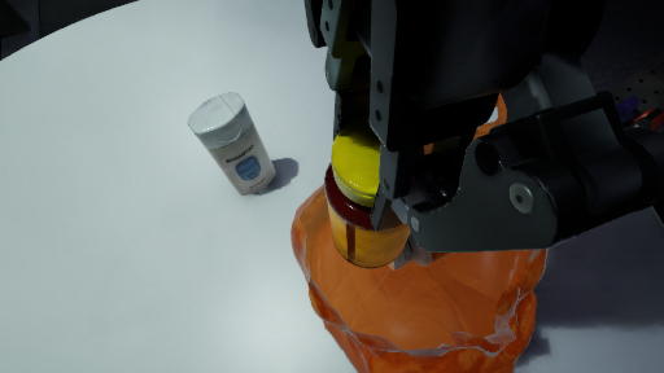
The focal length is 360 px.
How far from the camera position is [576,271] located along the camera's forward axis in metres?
0.327

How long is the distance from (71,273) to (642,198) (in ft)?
1.434

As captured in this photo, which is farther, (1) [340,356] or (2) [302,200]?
(2) [302,200]

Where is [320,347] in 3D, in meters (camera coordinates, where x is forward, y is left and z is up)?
(0.315, 0.010, -0.140)

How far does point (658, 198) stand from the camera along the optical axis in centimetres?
6.1

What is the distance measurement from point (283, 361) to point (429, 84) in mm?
296

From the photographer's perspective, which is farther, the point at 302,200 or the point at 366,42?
the point at 302,200

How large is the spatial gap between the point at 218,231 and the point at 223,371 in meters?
0.128

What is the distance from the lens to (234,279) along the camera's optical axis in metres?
0.345

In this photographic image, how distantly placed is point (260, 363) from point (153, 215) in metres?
0.187

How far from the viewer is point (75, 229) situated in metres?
0.379

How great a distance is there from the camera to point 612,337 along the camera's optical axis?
0.302m

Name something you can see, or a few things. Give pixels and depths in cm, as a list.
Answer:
- shampoo bottle (245, 167): 33.5 cm

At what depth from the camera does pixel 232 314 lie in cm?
33.2

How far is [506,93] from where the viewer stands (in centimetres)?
6.9

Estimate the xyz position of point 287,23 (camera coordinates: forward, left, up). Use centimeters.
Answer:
(48.7, 6.0, 21.8)

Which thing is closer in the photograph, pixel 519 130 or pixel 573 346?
pixel 519 130

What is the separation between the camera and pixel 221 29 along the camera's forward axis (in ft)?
1.612
